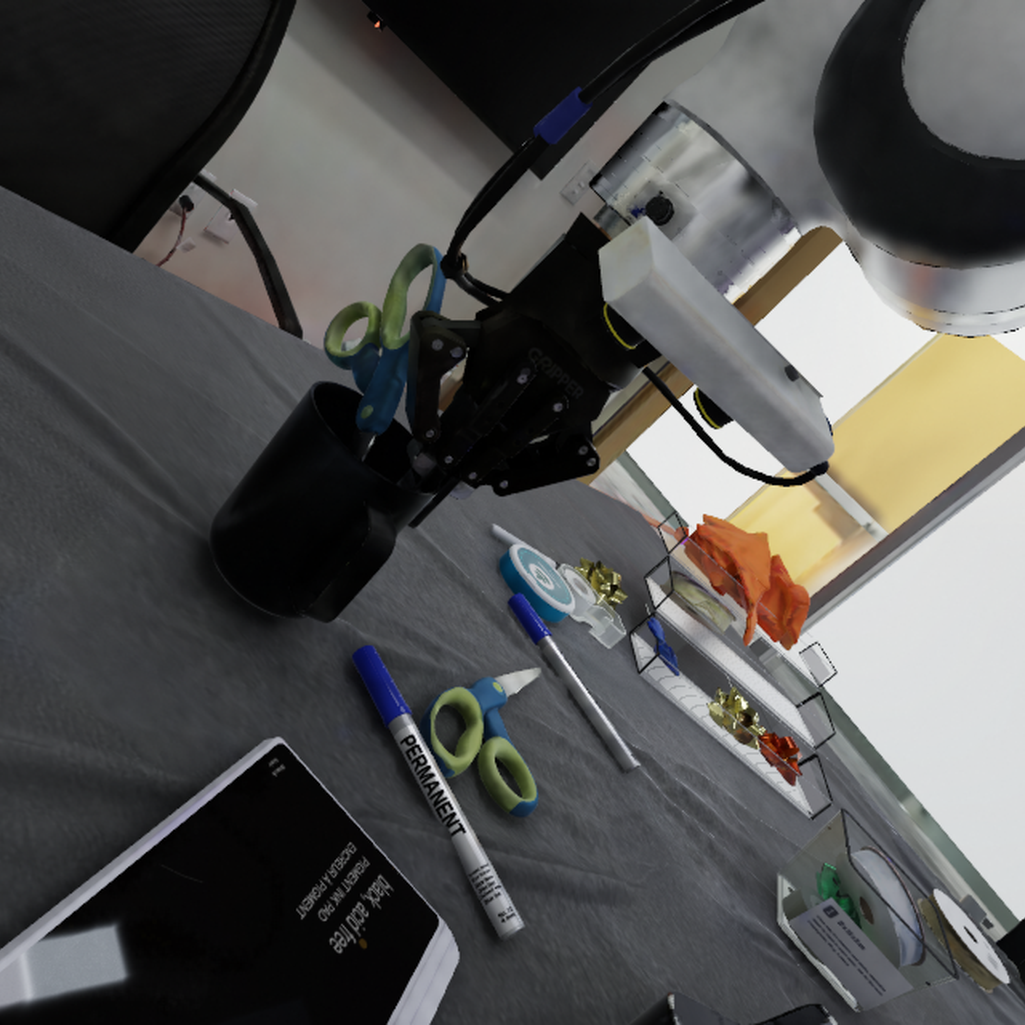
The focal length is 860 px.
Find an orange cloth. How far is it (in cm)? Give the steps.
Location: (755, 556)
Opposite edges: (723, 519), (784, 634)
Span in pixels = sqrt((784 - 723)^2 + (634 - 519)^2) = 130 px
True span: about 14.4 cm
Depth = focal length * true span / span in pixels = 860 * 14.4 / 130 = 95.3 cm
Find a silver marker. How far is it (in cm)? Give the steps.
Location: (494, 897)
Opposite edges: (398, 716), (514, 935)
Span in pixels = sqrt((514 - 398)^2 + (935 - 716)^2) = 248 px
True span: about 11.9 cm
Depth = focal length * true span / span in pixels = 860 * 11.9 / 248 = 41.3 cm
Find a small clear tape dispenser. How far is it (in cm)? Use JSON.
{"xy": [607, 617], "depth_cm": 81.3}
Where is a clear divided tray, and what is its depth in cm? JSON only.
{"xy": [780, 697], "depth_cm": 90.3}
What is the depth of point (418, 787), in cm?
44.6
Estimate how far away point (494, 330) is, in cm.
39.8
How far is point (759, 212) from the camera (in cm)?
35.2
